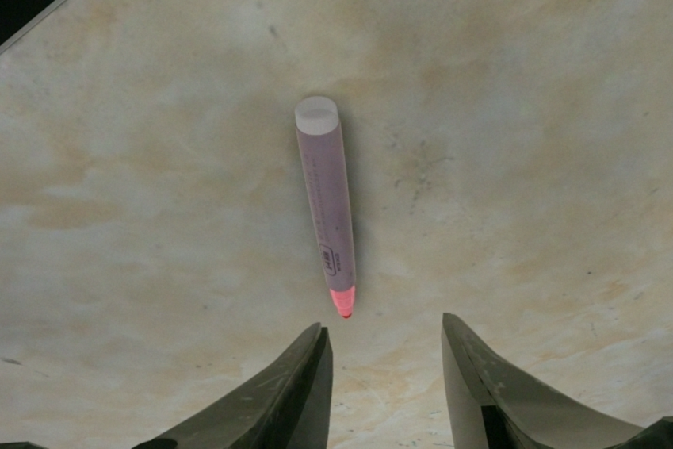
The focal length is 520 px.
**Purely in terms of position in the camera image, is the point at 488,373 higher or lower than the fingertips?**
In the camera image, the point at 488,373 appears lower than the fingertips.

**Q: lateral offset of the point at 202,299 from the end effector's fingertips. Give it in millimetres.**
71 millimetres to the left.

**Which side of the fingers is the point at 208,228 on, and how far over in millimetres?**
58 millimetres to the left to line up with the point at 208,228.

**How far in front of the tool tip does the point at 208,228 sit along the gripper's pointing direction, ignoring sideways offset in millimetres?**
Around 43 millimetres forward.

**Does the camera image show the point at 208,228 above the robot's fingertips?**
Yes.

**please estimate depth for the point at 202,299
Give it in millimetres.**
The depth is 204 millimetres.

